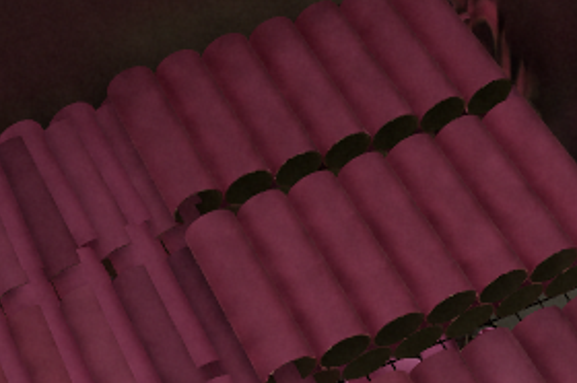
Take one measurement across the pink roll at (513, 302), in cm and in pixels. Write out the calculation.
Actual size ≈ 5.2 cm
Endpoints: (496, 314), (541, 283)
Size in the image = √((541 - 496)² + (314 - 283)²) = 55 px
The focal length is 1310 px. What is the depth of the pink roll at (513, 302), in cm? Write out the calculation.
Depth = focal length · actual size / size in the image = 1310 · 5.2 / 55 = 123.9 cm
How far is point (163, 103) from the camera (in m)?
1.315
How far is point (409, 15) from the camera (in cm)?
138.2
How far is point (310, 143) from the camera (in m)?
1.278
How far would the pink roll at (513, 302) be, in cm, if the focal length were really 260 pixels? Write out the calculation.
Depth = focal length · actual size / size in the image = 260 · 5.2 / 55 = 24.6 cm
